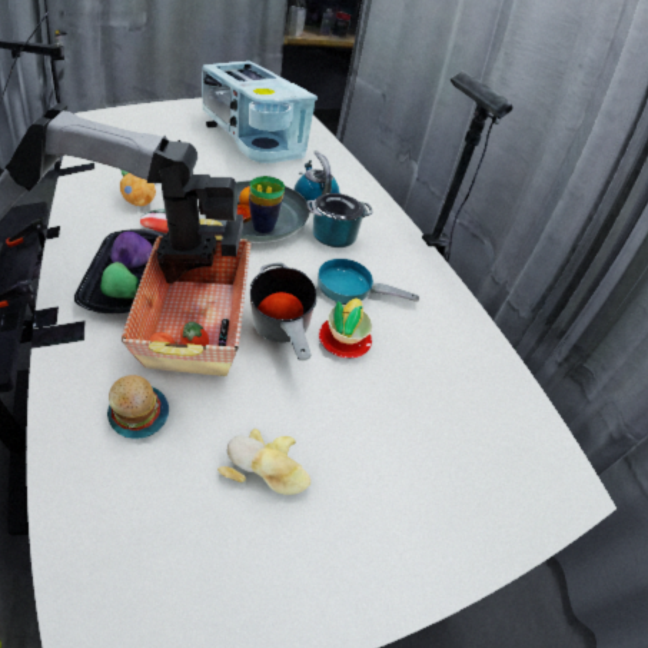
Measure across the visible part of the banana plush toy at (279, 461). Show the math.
Physical size ≈ 11.7 cm
Endpoints: (240, 434), (310, 482)
Apparent size = √((310 − 240)² + (482 − 434)²) = 85 px
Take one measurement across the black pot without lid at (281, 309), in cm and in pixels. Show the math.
Physical size ≈ 13.7 cm
Endpoints: (278, 343), (286, 266)
Apparent size = √((286 − 278)² + (343 − 266)²) = 77 px
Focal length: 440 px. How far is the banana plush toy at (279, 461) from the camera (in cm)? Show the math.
Distance = focal length × physical size ÷ apparent size = 440 × 11.7 ÷ 85 = 60.6 cm
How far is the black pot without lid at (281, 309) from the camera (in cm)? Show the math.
Distance = focal length × physical size ÷ apparent size = 440 × 13.7 ÷ 77 = 78.3 cm
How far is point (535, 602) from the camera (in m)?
1.087
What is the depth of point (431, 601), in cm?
49.0
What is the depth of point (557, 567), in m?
1.170
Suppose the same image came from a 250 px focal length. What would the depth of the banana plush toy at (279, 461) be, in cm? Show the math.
Distance = focal length × physical size ÷ apparent size = 250 × 11.7 ÷ 85 = 34.4 cm
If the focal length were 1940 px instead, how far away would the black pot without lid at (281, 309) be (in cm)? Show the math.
Distance = focal length × physical size ÷ apparent size = 1940 × 13.7 ÷ 77 = 345.2 cm
